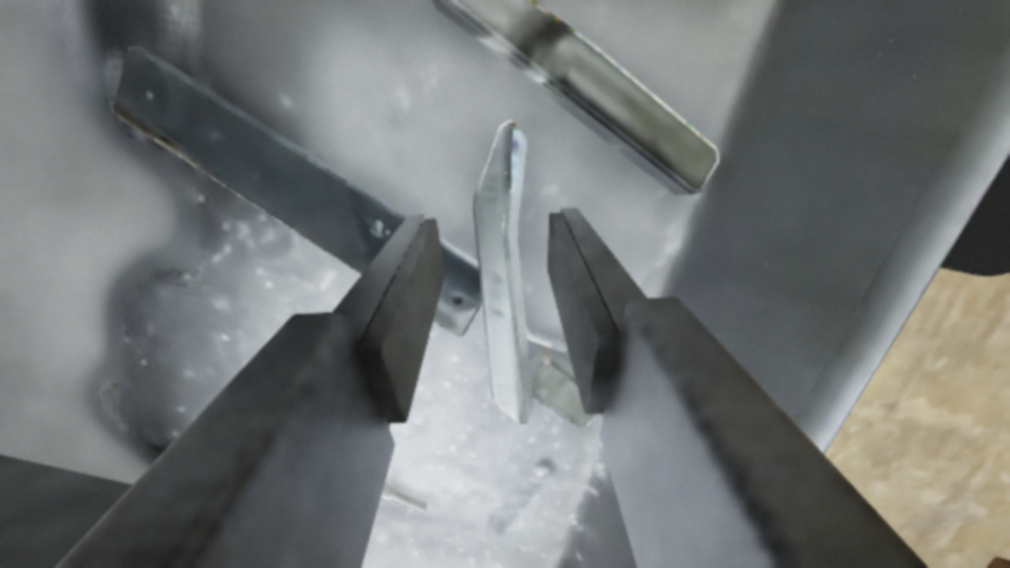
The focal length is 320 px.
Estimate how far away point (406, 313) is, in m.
0.056
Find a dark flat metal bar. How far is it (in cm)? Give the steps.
Location: (288, 166)
Edges: (230, 190), (270, 128)
Size in the image = √((270 - 230)² + (190 - 128)²) = 74 px
Real size ≈ 2.5 cm
Distance from the camera = focal length · real size / size in the image = 320 · 2.5 / 74 = 10.8 cm
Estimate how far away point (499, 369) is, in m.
0.102
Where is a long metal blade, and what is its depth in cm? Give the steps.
Location: (490, 223)
Edges: (498, 126), (506, 413)
Size in the image = √((506 - 498)² + (413 - 126)²) = 287 px
Real size ≈ 8.6 cm
Distance from the camera = focal length · real size / size in the image = 320 · 8.6 / 287 = 9.6 cm
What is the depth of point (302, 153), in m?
0.102
